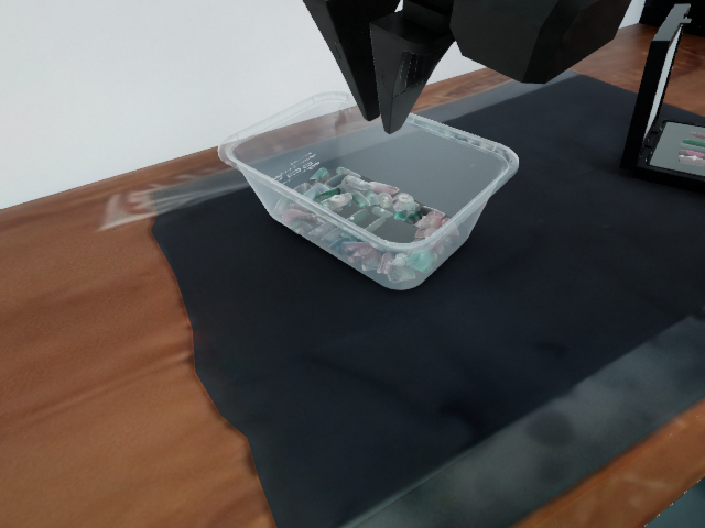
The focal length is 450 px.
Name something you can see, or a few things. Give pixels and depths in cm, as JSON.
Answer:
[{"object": "black display box", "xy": [661, 146], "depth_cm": 34.5}]

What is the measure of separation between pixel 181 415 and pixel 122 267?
0.131 meters

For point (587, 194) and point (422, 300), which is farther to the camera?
point (587, 194)

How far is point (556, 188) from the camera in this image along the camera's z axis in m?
0.331

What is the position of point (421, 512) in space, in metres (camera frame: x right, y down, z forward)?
(0.027, 0.098, 0.176)

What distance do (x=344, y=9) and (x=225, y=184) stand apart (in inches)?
7.74

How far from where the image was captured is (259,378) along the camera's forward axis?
228 mm

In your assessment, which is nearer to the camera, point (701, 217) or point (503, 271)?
point (503, 271)

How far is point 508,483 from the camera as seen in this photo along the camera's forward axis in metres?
0.182

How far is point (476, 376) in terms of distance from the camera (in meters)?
0.220

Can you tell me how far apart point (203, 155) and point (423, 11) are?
280mm

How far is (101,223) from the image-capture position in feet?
1.117

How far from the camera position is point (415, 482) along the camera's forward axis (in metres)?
0.185

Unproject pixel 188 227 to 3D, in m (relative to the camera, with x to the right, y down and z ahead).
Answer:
(-0.120, -0.027, 0.329)

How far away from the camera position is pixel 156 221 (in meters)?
0.337

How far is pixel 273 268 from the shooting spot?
0.946 ft

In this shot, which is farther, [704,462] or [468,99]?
[468,99]

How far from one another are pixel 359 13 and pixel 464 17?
0.262 feet
